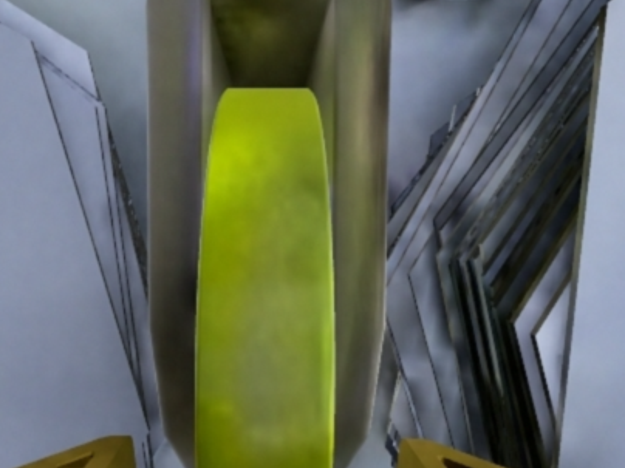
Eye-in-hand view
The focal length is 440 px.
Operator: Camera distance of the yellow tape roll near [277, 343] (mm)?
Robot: 66 millimeters.
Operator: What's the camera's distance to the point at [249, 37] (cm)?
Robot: 13.7 centimeters.
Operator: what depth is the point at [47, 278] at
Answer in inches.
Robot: 5.9 inches.
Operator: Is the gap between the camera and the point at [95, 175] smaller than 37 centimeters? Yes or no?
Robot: Yes.
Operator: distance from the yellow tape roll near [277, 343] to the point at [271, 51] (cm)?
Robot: 11.5 centimeters.
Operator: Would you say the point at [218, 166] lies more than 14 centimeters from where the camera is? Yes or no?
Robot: No.
